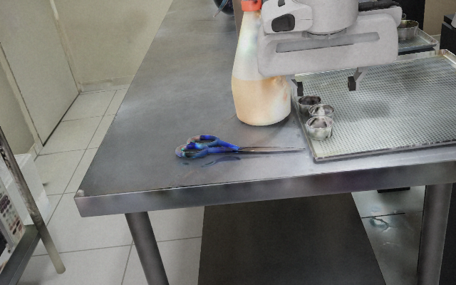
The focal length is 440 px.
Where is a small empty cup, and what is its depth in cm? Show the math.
Pixel: (323, 127)
Endpoints: (307, 128), (332, 128)
Size in pixels = 332 - 307 = 25 px
True size: about 3.9 cm
Distance = focal length * true size / size in pixels = 440 * 3.9 / 25 = 68.6 cm
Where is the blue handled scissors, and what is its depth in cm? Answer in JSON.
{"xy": [232, 147], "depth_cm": 71.8}
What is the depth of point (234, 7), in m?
1.100
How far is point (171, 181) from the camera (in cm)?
67.8
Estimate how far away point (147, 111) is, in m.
0.909
